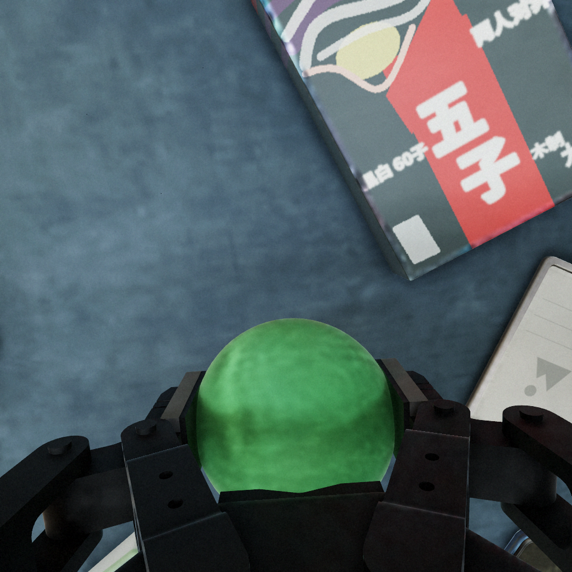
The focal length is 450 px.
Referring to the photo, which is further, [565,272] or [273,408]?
[565,272]

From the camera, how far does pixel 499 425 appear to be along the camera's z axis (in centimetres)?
10.9

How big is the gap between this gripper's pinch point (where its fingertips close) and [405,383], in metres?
0.041

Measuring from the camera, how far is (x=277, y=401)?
113 millimetres

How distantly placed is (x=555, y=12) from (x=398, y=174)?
8.0 centimetres

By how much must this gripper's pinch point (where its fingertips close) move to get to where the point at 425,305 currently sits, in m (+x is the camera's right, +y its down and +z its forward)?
(0.062, -0.028, 0.053)

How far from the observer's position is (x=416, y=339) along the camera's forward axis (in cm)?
20.8

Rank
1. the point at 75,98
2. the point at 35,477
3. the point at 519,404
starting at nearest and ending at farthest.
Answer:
the point at 35,477
the point at 75,98
the point at 519,404

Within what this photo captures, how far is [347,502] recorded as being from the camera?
0.260 feet

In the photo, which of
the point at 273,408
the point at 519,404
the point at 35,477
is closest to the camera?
the point at 35,477

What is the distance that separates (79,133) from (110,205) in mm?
33

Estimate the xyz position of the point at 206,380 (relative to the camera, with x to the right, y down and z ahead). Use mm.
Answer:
(-23, 28, 131)

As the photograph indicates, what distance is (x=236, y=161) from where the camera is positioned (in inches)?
7.62

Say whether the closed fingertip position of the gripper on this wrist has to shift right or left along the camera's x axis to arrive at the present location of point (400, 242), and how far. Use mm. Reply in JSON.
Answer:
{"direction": "right", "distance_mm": 44}

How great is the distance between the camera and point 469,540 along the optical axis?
6.9 centimetres

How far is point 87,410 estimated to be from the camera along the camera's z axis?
0.702ft

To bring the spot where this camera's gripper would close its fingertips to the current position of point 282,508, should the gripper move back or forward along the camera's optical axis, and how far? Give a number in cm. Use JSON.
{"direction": "back", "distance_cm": 7.3}

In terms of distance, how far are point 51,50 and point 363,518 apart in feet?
0.683

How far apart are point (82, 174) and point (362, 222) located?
0.408 ft

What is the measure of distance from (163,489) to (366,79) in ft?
0.508

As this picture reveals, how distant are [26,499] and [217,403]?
1.89 inches

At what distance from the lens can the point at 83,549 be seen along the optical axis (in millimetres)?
100

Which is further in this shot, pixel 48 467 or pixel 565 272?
pixel 565 272

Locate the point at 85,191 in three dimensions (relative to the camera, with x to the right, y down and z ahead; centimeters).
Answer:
(-8.8, -4.1, 19.6)

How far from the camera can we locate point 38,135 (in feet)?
0.629

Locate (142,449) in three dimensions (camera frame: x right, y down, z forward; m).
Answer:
(-0.032, 0.037, 0.100)

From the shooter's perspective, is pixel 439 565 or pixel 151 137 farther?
pixel 151 137
